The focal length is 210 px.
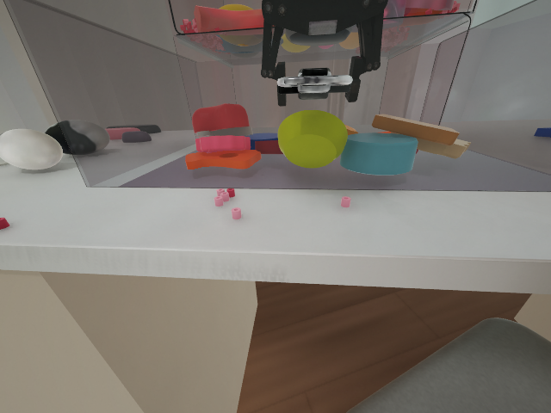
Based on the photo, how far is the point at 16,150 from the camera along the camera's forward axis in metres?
0.206

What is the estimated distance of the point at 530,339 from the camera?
1.280ft

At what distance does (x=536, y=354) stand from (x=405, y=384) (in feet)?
0.826

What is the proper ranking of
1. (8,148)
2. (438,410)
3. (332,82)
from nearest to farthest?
(332,82) → (8,148) → (438,410)

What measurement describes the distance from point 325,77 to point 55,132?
352 millimetres

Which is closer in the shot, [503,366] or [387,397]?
[387,397]

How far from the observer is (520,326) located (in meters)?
0.413

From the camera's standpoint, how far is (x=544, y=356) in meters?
0.364

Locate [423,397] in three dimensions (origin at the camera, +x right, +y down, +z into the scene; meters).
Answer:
(0.229, 0.297, 0.322)

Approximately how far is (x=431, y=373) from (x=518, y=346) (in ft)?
0.613

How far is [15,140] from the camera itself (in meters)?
0.205

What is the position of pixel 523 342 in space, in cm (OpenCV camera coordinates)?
(46.1, 25.3, 38.7)

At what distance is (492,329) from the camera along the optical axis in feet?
1.349

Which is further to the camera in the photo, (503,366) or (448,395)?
(503,366)

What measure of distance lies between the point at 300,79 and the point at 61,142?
33.7cm

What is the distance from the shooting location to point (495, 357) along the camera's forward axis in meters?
0.366

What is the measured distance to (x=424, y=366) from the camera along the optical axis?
364 millimetres

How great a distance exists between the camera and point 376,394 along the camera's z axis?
0.339 meters

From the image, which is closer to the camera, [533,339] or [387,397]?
[387,397]

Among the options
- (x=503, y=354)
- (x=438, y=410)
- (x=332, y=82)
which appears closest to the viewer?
(x=332, y=82)

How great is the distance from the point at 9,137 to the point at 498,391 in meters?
0.719

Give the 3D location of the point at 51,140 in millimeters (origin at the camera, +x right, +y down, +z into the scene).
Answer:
(-238, -70, 220)

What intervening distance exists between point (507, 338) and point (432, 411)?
0.230 meters
